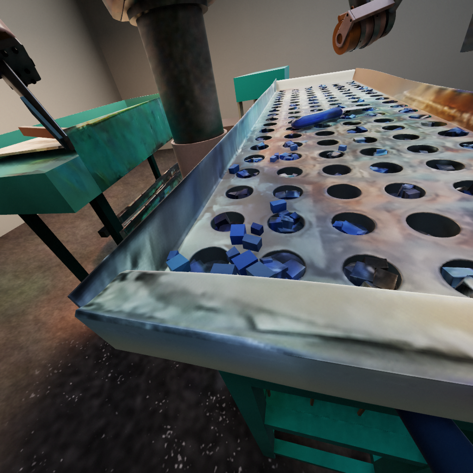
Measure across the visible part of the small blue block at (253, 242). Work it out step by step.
Physical size ≈ 1.8 cm
Edges: (242, 240), (262, 245)
Apparent size = √((262 - 242)² + (245 - 240)²) = 21 px
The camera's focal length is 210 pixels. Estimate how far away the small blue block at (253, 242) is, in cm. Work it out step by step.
Depth = focal length × physical size / apparent size = 210 × 1.8 / 21 = 18.0 cm
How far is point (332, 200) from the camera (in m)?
0.213
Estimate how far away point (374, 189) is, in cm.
21.9
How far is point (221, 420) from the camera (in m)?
0.746
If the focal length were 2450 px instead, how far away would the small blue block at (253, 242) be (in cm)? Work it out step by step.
Depth = focal length × physical size / apparent size = 2450 × 1.8 / 21 = 210.0 cm
